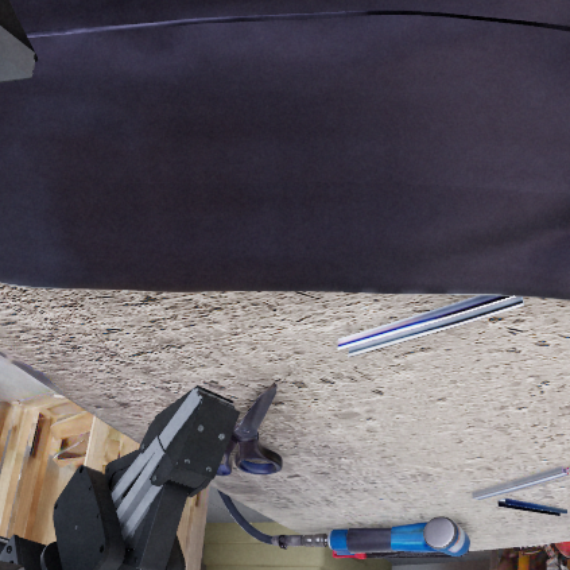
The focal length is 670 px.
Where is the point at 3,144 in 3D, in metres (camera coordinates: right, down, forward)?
(-0.122, -0.059, 0.268)

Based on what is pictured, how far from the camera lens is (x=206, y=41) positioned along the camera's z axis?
218 millimetres

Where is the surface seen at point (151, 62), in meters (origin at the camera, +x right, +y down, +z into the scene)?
(-0.048, -0.079, 0.227)

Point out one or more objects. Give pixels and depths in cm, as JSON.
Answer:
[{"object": "blue staple gun", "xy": [434, 536], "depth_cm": 80.3}, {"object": "staple strip", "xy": [433, 324], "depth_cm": 40.1}, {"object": "black handled scissors", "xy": [243, 431], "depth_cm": 56.7}]

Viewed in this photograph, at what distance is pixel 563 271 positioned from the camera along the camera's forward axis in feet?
1.02

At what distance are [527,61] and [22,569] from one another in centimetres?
21.5

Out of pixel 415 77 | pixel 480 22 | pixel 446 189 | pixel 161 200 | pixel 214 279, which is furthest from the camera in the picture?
pixel 214 279

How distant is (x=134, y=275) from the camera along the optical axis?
0.35 meters

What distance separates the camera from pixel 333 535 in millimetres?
884

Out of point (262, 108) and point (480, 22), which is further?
point (262, 108)

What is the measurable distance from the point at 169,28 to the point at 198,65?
0.02m

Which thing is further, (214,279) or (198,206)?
(214,279)

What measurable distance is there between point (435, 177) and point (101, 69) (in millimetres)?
139

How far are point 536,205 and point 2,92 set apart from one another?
0.23m

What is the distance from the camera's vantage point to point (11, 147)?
269mm

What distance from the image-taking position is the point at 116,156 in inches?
10.78

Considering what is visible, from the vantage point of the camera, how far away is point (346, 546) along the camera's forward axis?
867 mm

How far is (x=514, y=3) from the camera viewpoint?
0.637ft
